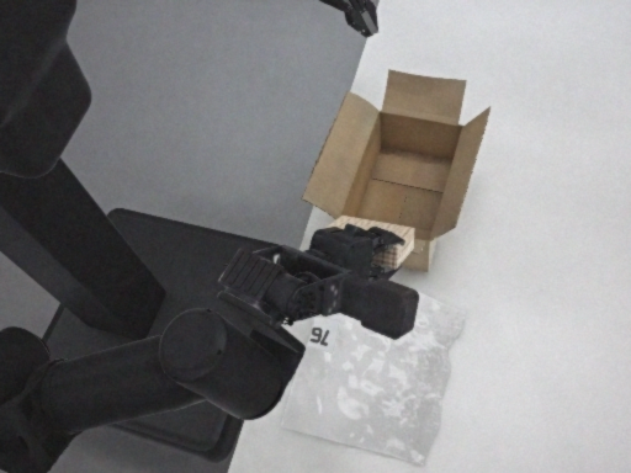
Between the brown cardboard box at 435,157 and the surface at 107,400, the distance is 728 millimeters.
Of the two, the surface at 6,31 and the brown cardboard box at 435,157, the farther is the brown cardboard box at 435,157.
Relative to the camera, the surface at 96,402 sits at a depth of 660 millimeters.
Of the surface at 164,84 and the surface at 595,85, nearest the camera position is the surface at 595,85.
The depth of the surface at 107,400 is 657 millimeters.
